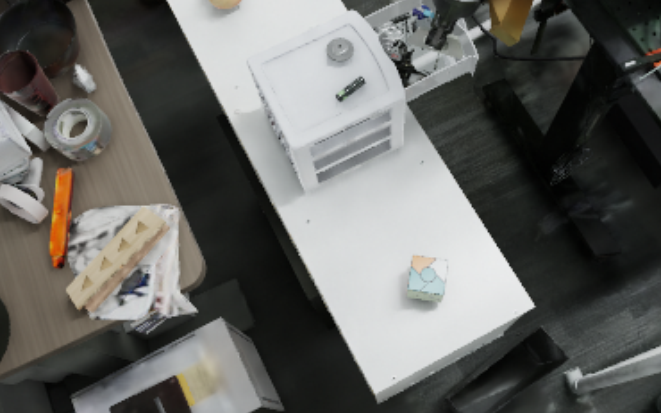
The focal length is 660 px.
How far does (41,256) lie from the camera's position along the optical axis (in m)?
1.23

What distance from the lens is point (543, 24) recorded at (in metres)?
1.37

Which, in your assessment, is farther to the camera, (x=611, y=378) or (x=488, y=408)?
(x=488, y=408)

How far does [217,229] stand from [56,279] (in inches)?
31.13

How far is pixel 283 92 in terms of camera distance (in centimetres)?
102.4

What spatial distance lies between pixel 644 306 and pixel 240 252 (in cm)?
115.9

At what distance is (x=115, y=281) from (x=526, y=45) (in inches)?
59.57

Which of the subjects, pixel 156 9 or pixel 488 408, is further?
pixel 156 9

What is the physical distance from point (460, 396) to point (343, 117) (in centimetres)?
105.8

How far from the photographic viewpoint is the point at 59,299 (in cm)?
120.1

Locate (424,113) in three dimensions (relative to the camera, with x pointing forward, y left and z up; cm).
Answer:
(205.5, -29.4, 28.9)

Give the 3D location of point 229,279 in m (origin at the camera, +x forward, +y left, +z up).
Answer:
(1.929, 0.296, -0.217)

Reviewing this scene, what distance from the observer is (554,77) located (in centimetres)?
205.7

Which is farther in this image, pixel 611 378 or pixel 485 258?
pixel 611 378

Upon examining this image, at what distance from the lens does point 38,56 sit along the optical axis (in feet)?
4.52

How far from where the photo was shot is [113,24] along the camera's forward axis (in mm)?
2267

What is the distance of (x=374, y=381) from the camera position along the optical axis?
103.2 centimetres

